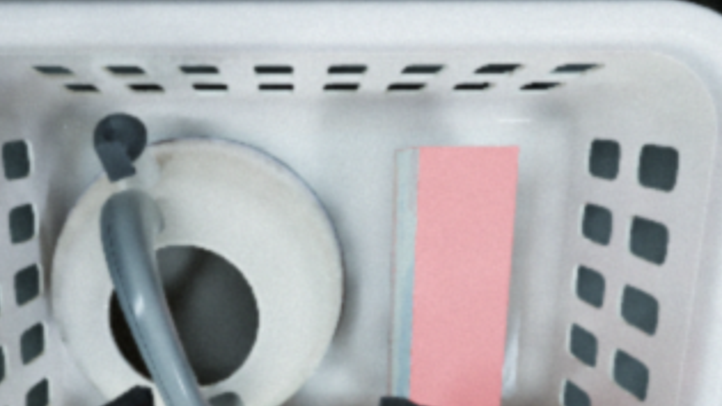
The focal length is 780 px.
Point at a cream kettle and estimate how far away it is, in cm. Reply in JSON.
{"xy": [163, 274], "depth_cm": 34.7}
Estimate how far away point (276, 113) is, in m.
0.33
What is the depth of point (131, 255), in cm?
23.0
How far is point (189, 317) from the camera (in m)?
0.35
